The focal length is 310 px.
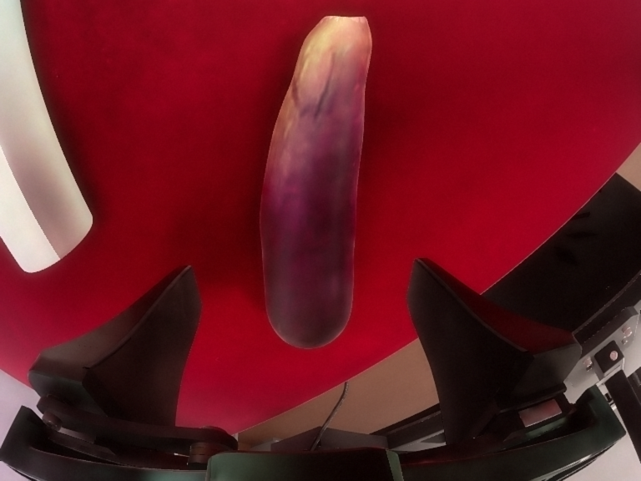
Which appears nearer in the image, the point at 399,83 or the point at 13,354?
the point at 399,83

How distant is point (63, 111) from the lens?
10.2 centimetres

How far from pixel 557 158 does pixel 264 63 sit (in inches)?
6.44

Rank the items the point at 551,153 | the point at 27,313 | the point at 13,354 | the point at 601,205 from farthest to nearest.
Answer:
the point at 601,205 → the point at 13,354 → the point at 27,313 → the point at 551,153

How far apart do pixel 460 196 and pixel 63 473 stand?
0.605 ft

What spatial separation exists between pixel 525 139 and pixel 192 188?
6.67 inches

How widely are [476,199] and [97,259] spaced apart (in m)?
0.224

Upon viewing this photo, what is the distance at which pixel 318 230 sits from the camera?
0.111m

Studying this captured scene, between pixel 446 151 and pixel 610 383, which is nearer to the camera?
pixel 446 151

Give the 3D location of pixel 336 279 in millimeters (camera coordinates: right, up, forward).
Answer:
(7, -16, 127)

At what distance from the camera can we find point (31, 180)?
85 millimetres

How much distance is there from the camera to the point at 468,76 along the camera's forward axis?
0.112 metres

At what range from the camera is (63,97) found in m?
0.098

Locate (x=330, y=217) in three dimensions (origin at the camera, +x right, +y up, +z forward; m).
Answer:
(0.004, 0.008, 0.110)

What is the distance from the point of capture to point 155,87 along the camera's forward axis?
106 mm

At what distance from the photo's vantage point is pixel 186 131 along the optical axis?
0.392 ft

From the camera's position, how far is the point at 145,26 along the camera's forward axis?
89 mm
